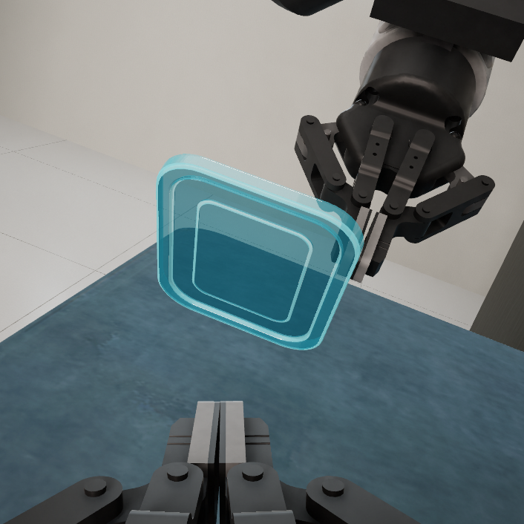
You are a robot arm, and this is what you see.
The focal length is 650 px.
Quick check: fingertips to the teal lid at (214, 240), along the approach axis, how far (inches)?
8.0

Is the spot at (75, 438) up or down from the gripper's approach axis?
down

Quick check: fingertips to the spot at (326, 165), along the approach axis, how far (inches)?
8.6

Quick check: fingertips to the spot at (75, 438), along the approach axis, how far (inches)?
8.5

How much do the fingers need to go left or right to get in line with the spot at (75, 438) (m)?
0.102 left

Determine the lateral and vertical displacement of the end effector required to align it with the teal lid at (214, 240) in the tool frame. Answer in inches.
0.4 left / 0.6 up

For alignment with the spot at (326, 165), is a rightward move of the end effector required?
yep

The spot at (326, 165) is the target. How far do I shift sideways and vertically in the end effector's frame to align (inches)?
2.3 right / 2.3 up

